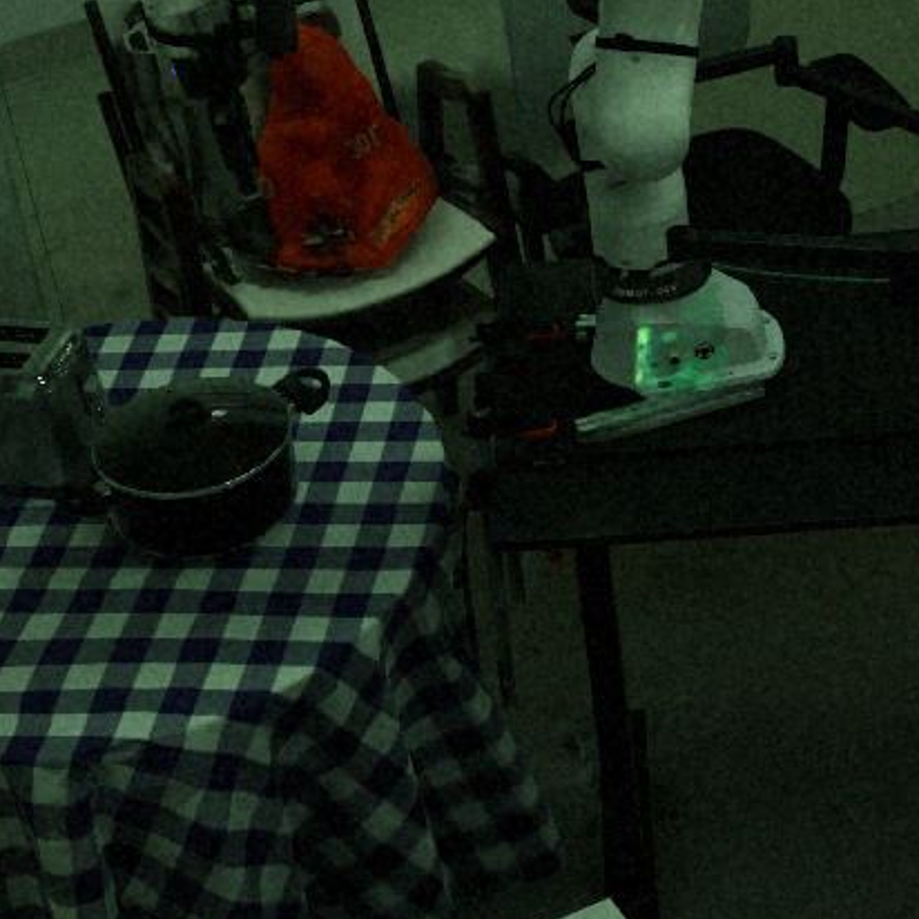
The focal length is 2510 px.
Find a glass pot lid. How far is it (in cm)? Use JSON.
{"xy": [199, 445], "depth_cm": 301.2}
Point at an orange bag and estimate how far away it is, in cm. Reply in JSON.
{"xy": [329, 188], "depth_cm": 400.0}
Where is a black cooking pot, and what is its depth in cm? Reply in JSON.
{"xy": [166, 536], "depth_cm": 301.2}
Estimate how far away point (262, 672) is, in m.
2.848
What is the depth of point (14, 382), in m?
3.102
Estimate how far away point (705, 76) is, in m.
3.284
